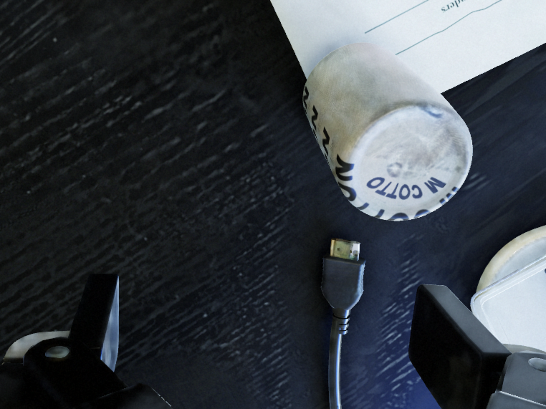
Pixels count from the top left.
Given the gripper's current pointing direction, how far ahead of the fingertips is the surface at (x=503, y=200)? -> 5.8 inches
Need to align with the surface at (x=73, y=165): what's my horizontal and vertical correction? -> left by 2.9 inches; up by 0.2 inches
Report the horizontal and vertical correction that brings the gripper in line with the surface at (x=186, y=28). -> left by 0.8 inches; up by 2.7 inches
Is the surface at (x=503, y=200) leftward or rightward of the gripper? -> right
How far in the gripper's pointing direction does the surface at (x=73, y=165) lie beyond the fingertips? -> 5.5 inches
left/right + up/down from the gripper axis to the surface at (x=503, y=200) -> right by 5.6 inches; down by 0.7 inches
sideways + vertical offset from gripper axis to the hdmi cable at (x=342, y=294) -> right by 2.3 inches; down by 2.4 inches
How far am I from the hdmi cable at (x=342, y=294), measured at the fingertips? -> 6.1 inches
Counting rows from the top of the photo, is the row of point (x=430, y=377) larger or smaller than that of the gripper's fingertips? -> larger
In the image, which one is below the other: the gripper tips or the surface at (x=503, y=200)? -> the gripper tips
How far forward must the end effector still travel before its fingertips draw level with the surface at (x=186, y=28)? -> 5.7 inches
